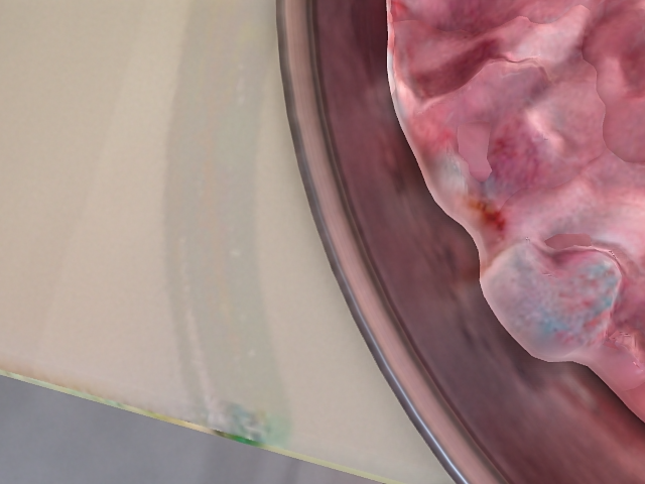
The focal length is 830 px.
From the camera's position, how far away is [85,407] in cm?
65.6

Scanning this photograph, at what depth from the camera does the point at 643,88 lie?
142 millimetres

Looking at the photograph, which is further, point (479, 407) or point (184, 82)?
point (184, 82)

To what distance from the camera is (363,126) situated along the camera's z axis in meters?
0.146

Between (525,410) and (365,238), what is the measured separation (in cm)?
4.3

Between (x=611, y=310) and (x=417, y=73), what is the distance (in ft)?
0.193

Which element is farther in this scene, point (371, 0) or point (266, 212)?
point (266, 212)

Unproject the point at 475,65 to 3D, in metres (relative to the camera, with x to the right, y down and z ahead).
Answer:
(0.029, -0.034, 0.157)

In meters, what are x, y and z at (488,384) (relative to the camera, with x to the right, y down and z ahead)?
(0.028, 0.024, 0.140)

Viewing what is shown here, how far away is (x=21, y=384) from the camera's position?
667 millimetres

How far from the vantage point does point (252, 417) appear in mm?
175

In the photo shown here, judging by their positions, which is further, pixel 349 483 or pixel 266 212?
pixel 349 483

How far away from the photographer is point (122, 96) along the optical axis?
0.190 metres

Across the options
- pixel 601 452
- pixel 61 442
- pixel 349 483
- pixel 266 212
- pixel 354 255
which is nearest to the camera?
pixel 354 255

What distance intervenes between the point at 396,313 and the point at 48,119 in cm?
10.6

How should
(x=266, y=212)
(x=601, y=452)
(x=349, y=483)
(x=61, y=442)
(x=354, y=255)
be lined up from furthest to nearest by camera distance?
(x=61, y=442), (x=349, y=483), (x=266, y=212), (x=601, y=452), (x=354, y=255)

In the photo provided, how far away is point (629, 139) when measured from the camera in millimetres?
140

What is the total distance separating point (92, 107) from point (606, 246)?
0.117 m

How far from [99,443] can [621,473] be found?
56.3cm

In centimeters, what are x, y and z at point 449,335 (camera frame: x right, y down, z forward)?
(2.2, 1.6, 14.0)

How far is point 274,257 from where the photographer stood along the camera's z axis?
17.9 cm

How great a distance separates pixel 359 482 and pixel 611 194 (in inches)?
19.86

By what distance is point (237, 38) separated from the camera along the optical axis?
18.8cm
